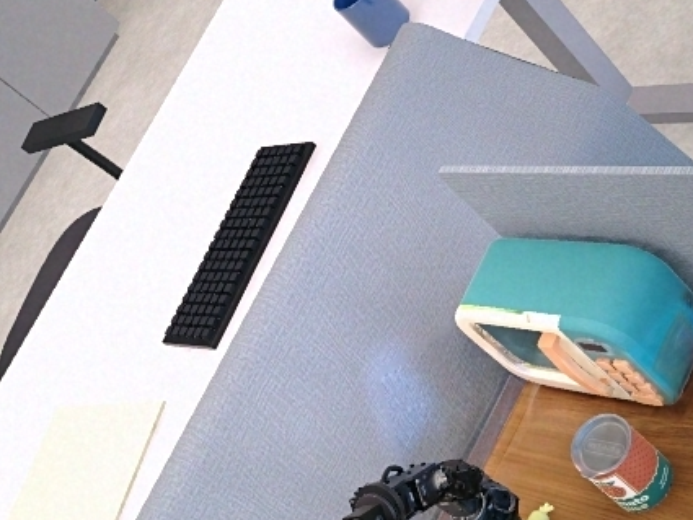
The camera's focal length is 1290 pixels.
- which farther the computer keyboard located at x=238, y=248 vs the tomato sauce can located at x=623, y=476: the computer keyboard
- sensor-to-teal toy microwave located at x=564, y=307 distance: 4.1 feet
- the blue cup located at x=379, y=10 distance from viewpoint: 6.4 feet
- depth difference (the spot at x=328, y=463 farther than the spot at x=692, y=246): 0.9 feet
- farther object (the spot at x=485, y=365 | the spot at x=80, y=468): the spot at x=80, y=468
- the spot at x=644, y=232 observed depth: 4.1 feet
